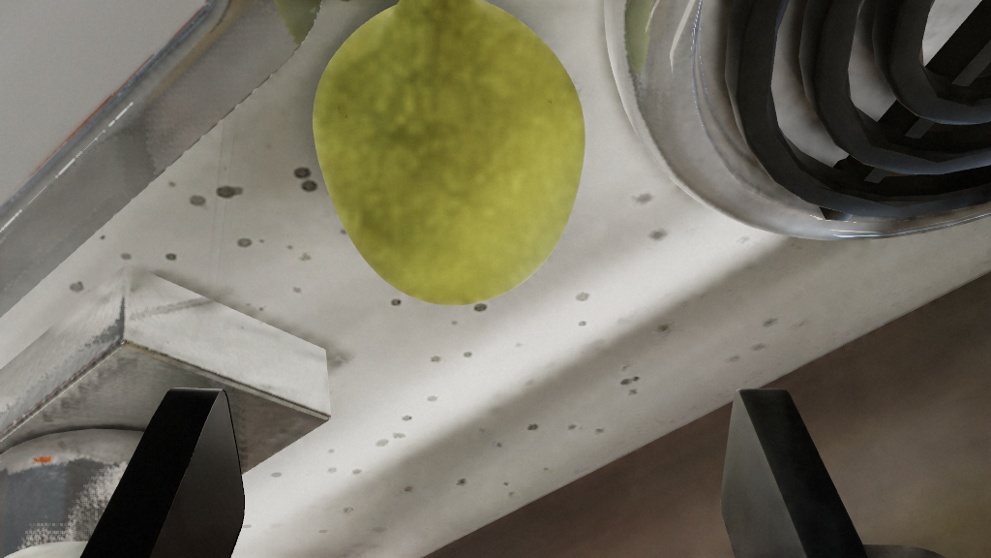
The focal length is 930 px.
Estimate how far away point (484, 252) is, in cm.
12.7
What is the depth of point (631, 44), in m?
0.14
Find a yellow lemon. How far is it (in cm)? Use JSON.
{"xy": [453, 176], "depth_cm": 11.8}
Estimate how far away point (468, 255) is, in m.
0.13
